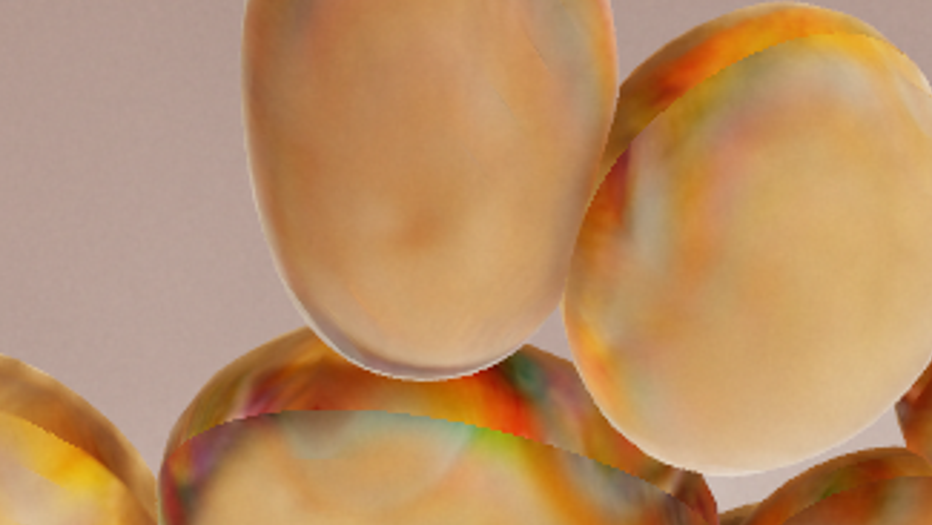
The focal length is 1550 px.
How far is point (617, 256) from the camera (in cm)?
15.1
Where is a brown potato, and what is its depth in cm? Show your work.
Pixel: (382, 230)
Endpoints: (241, 103), (615, 103)
Apparent span = 615 − 241 = 374 px
Real span ≈ 3.6 cm
Distance = focal length × real span / apparent span = 1550 × 3.6 / 374 = 14.9 cm
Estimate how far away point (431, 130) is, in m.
0.140
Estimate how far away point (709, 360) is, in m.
0.153
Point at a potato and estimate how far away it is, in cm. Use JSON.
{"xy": [821, 222], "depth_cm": 14.3}
